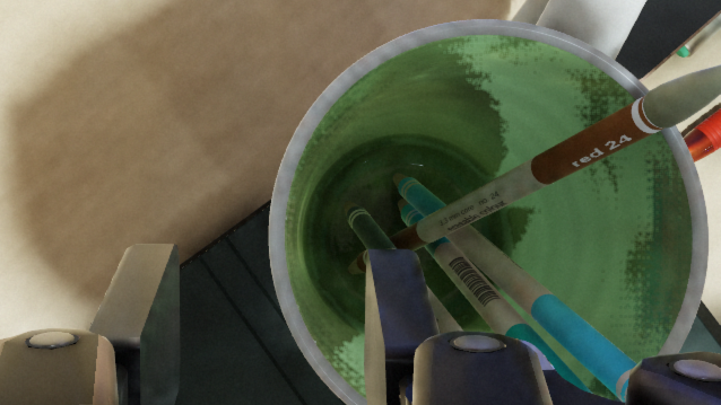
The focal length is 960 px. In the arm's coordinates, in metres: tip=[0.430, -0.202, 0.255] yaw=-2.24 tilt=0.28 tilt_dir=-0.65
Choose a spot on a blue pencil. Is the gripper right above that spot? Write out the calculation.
Blue pencil: at (605, 366)
Spot straight below the gripper: (285, 275)
Gap right in the image ~ 0.061 m
Gap up in the image ~ -0.011 m
Image right, in the arm's axes = (cos(yaw), sin(yaw)) = (cos(-2.24), sin(-2.24)) = (-0.620, -0.784)
Image up, in the arm's axes = (-sin(yaw), cos(yaw)) = (0.784, -0.620)
Move = gap right * image right + gap up * image up = 0.061 * (-0.620, -0.784) + (-0.011) * (0.784, -0.620) = (-0.046, -0.041) m
New position = tip + move = (0.430, -0.202) + (-0.046, -0.041) = (0.384, -0.243) m
Length of the move = sqrt((-0.046)**2 + (-0.041)**2) = 0.062 m
Lined up (within 0.02 m)? 0.062 >= 0.02, so no
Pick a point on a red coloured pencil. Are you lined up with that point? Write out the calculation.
Red coloured pencil: at (678, 99)
Spot straight below the gripper: (285, 275)
Gap right in the image ~ 0.070 m
Gap up in the image ~ 0.036 m
Image right, in the arm's axes = (cos(yaw), sin(yaw)) = (cos(-2.24), sin(-2.24)) = (-0.620, -0.784)
Image up, in the arm's axes = (-sin(yaw), cos(yaw)) = (0.784, -0.620)
Move = gap right * image right + gap up * image up = 0.070 * (-0.620, -0.784) + 0.036 * (0.784, -0.620) = (-0.015, -0.077) m
New position = tip + move = (0.430, -0.202) + (-0.015, -0.077) = (0.415, -0.279) m
Length of the move = sqrt((-0.015)**2 + (-0.077)**2) = 0.078 m
Lined up (within 0.02 m)? 0.078 >= 0.02, so no
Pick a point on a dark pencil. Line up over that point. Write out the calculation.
Dark pencil: at (357, 218)
Spot straight below the gripper: (285, 275)
Gap right in the image ~ 0.023 m
Gap up in the image ~ 0.019 m
Image right, in the arm's axes = (cos(yaw), sin(yaw)) = (cos(-2.24), sin(-2.24)) = (-0.620, -0.784)
Image up, in the arm's axes = (-sin(yaw), cos(yaw)) = (0.784, -0.620)
Move = gap right * image right + gap up * image up = 0.023 * (-0.620, -0.784) + 0.019 * (0.784, -0.620) = (0.001, -0.030) m
New position = tip + move = (0.430, -0.202) + (0.001, -0.030) = (0.431, -0.232) m
Length of the move = sqrt(0.001**2 + (-0.030)**2) = 0.030 m
Already lined up (within 0.02 m)? 0.030 >= 0.02, so no
